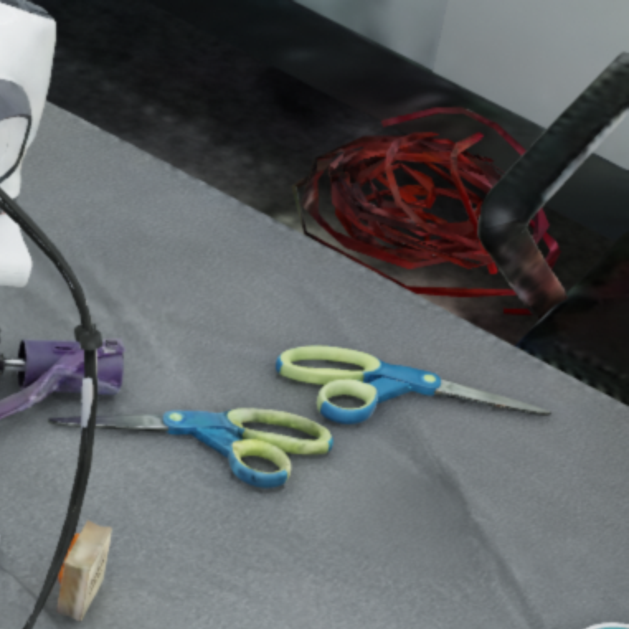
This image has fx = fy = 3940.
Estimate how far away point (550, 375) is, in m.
3.010
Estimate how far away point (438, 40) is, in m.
4.499
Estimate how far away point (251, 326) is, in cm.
300.9
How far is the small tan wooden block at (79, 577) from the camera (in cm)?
270.9
